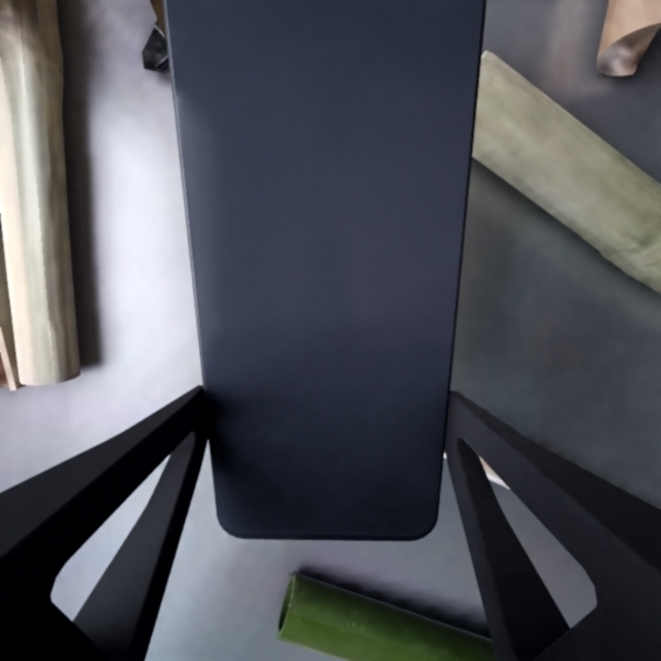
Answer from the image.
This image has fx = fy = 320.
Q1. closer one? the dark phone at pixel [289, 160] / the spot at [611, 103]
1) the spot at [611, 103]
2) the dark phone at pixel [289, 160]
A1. 2

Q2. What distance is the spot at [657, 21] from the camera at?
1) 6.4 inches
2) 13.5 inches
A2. 1

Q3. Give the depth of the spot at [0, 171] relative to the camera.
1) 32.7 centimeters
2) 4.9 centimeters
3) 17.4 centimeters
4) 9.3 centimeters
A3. 3

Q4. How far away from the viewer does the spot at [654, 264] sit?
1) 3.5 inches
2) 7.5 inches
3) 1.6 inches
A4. 2

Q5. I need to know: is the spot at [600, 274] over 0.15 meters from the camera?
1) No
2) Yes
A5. 2

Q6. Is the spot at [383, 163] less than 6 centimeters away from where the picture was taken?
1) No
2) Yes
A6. 1

